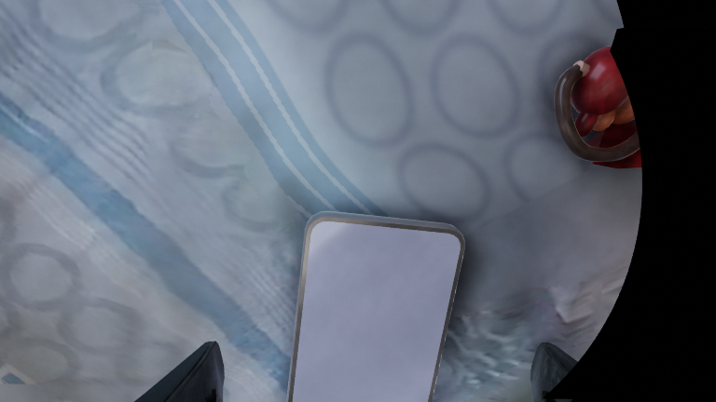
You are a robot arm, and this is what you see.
(1) Between the phone near <370, 298> and the spot at <308, 265>, what's the distance? Answer in a sentence.
Solution: That's roughly 3.4 cm.
(2) is the spot at <305, 193> closer than 30 cm to the camera
Solution: Yes
(3) Give the depth of the phone near <370, 298> relative to the camera. Tell me briefly.
Solution: About 18.1 cm from the camera.
(4) How far off is the spot at <308, 265> from whoever took this picture? Tell me briefly.
Solution: Estimated at 17.4 cm.
(5) Depth reading at the spot at <238, 151>? Tell me briefly.
Solution: Approximately 16.8 cm.
(6) Estimate the distance between the camera and the spot at <474, 5>. Answer in a sentence.
Solution: It's roughly 15.8 cm from the lens.
(7) What depth would a depth sensor at the camera report for the spot at <216, 209>? Tell me briefly.
Solution: Approximately 16.8 cm.
